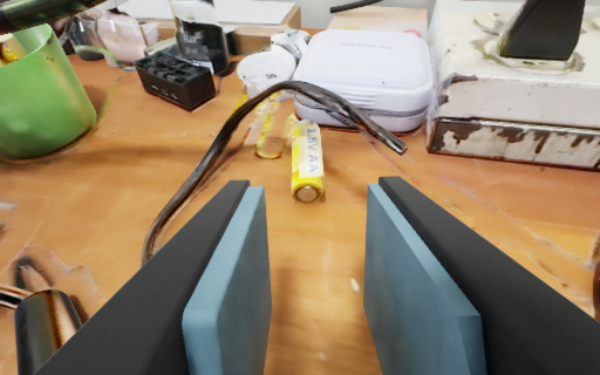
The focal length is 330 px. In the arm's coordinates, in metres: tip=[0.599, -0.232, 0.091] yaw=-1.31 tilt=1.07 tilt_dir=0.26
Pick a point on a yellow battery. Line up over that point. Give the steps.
Yellow battery: pixel (311, 188)
Spot straight below the gripper: (314, 335)
Offset right in the picture ≈ 0.000 m
Offset up in the picture ≈ 0.055 m
Picture right, in the arm's axes = (cos(yaw), sin(yaw)) = (cos(-1.31), sin(-1.31)) = (0.258, -0.966)
Picture up, in the arm's axes = (-sin(yaw), cos(yaw)) = (0.966, 0.258)
Move = offset right · picture right + offset up · picture up = 0.000 · (0.258, -0.966) + 0.055 · (0.966, 0.258) = (0.053, 0.014) m
Target = tip + move = (0.599, -0.232) + (0.053, 0.014) = (0.652, -0.218) m
Distance to move = √(0.053² + 0.014²) = 0.055 m
Lined up to begin with (within 0.02 m)? 0.055 ≥ 0.02, so no
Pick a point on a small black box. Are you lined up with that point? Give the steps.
Small black box: pixel (191, 88)
Spot straight below the gripper: (314, 335)
Offset right in the picture ≈ -0.065 m
Offset up in the picture ≈ 0.132 m
Picture right, in the arm's axes = (cos(yaw), sin(yaw)) = (cos(-1.31), sin(-1.31)) = (0.258, -0.966)
Picture up, in the arm's axes = (-sin(yaw), cos(yaw)) = (0.966, 0.258)
Move = offset right · picture right + offset up · picture up = -0.065 · (0.258, -0.966) + 0.132 · (0.966, 0.258) = (0.111, 0.097) m
Target = tip + move = (0.599, -0.232) + (0.111, 0.097) = (0.710, -0.135) m
Distance to move = √(0.111² + 0.097²) = 0.147 m
Lined up (within 0.02 m)? 0.147 ≥ 0.02, so no
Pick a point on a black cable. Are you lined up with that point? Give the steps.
Black cable: pixel (243, 113)
Spot straight below the gripper: (314, 335)
Offset right in the picture ≈ -0.029 m
Offset up in the picture ≈ 0.089 m
Picture right, in the arm's axes = (cos(yaw), sin(yaw)) = (cos(-1.31), sin(-1.31)) = (0.258, -0.966)
Picture up, in the arm's axes = (-sin(yaw), cos(yaw)) = (0.966, 0.258)
Move = offset right · picture right + offset up · picture up = -0.029 · (0.258, -0.966) + 0.089 · (0.966, 0.258) = (0.078, 0.051) m
Target = tip + move = (0.599, -0.232) + (0.078, 0.051) = (0.677, -0.181) m
Distance to move = √(0.078² + 0.051²) = 0.093 m
Lined up (within 0.02 m)? 0.093 ≥ 0.02, so no
